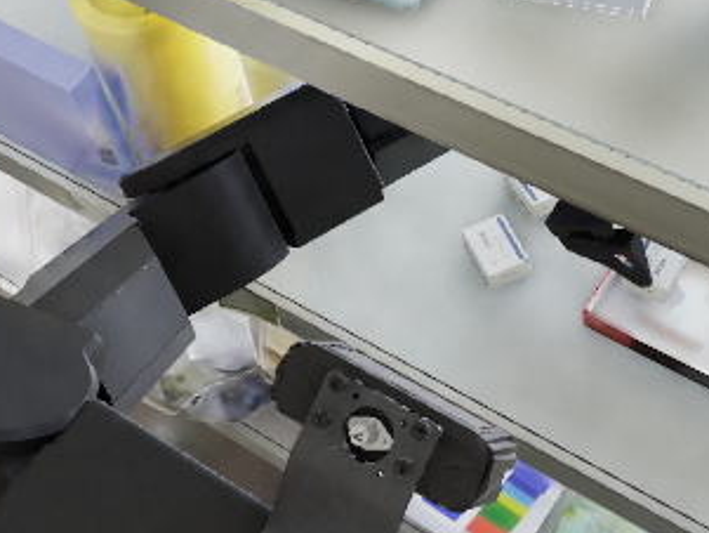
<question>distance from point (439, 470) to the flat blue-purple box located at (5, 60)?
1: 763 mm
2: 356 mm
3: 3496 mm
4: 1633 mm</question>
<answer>1</answer>
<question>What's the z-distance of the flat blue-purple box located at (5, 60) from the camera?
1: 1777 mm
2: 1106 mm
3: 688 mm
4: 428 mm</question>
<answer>2</answer>
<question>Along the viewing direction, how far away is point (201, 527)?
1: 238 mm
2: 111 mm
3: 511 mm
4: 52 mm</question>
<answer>3</answer>
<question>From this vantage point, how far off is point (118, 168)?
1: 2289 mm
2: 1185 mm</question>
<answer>2</answer>
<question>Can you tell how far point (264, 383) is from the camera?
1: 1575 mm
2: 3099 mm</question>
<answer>1</answer>
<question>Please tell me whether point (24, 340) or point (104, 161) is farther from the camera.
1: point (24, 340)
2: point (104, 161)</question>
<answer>2</answer>
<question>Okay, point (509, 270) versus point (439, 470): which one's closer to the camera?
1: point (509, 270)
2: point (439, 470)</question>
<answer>2</answer>
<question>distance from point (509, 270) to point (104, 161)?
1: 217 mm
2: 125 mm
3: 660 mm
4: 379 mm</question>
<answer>4</answer>
